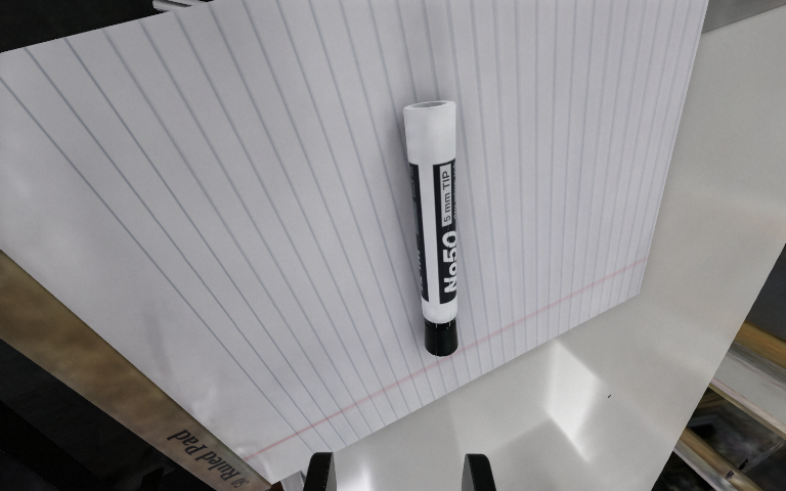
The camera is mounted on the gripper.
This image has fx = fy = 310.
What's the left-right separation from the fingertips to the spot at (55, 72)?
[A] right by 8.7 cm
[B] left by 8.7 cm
B
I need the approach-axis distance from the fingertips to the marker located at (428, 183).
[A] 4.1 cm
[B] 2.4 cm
A
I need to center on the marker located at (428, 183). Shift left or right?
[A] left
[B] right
B
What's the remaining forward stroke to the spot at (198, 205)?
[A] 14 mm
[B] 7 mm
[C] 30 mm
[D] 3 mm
C
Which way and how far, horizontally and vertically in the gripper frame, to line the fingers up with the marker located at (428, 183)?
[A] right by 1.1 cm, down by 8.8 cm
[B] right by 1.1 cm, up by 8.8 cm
B
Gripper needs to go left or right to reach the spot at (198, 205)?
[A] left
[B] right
A
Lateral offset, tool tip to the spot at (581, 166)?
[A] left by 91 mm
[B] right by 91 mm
B
